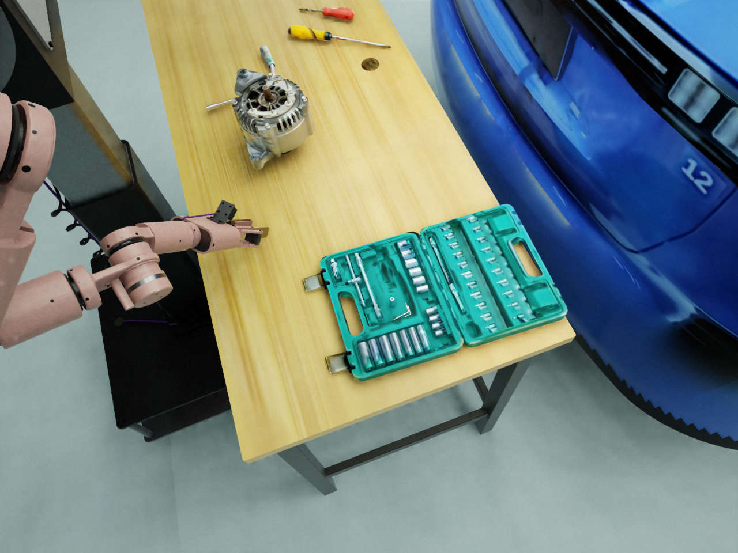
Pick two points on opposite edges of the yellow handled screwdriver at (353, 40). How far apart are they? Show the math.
True size ≈ 26.7 cm
Edges: (287, 29), (391, 47)
Size in pixels = sqrt((391 - 287)^2 + (47 - 29)^2) = 106 px
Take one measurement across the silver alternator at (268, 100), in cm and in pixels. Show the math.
True size ≈ 17.3 cm
Edges: (259, 72), (287, 153)
Size in pixels = sqrt((287 - 259)^2 + (153 - 72)^2) = 86 px
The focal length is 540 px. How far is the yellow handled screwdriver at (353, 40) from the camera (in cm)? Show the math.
Depth = focal length * true size / size in pixels = 540 * 26.7 / 106 = 136.0 cm
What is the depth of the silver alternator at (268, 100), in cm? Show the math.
Depth = focal length * true size / size in pixels = 540 * 17.3 / 86 = 108.6 cm
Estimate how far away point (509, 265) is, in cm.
99.1
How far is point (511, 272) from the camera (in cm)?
98.6
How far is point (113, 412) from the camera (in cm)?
175.1
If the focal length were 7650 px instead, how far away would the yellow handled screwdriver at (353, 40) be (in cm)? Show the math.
Depth = focal length * true size / size in pixels = 7650 * 26.7 / 106 = 1926.9 cm
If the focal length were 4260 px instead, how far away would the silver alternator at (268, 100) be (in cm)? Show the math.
Depth = focal length * true size / size in pixels = 4260 * 17.3 / 86 = 857.0 cm
